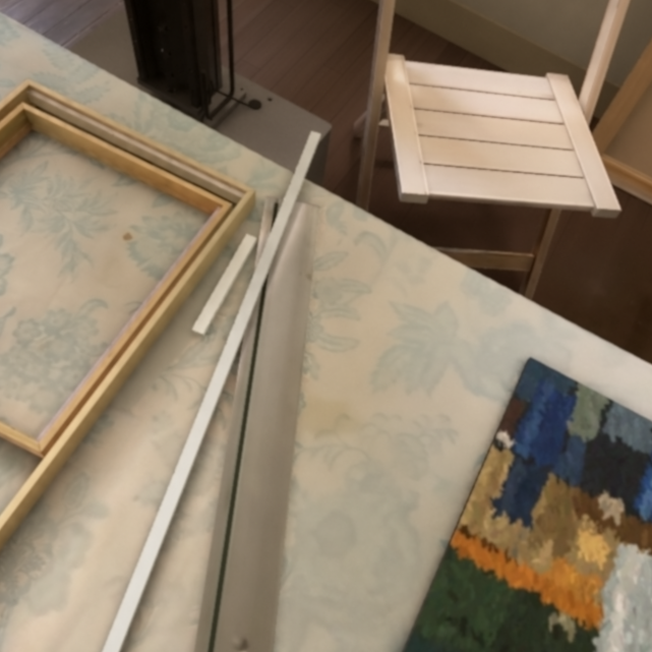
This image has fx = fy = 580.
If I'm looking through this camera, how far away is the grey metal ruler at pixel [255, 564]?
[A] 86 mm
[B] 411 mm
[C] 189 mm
B
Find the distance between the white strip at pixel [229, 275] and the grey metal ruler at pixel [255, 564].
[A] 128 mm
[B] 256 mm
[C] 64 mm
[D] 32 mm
B
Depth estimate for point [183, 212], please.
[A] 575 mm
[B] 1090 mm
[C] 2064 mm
A
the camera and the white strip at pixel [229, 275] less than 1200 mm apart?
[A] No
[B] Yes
B
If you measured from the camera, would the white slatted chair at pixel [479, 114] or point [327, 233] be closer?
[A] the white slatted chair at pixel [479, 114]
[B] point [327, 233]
B
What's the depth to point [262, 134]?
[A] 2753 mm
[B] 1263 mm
B
